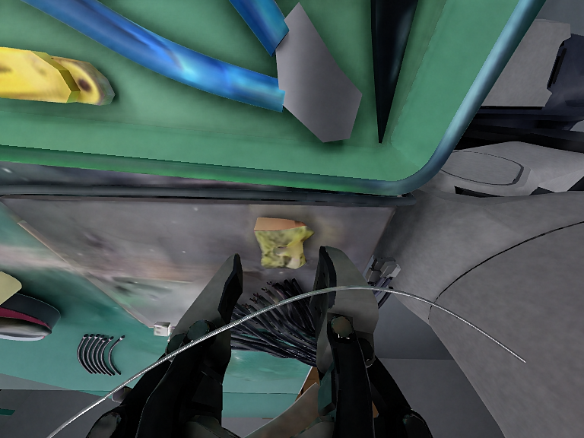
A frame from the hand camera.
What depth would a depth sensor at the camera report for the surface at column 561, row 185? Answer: 31.2cm
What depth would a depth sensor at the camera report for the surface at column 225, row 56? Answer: 6.8cm
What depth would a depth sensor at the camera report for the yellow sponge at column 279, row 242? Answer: 10.6cm
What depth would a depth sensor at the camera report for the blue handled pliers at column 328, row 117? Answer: 7.0cm
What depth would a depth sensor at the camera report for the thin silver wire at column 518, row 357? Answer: 4.5cm
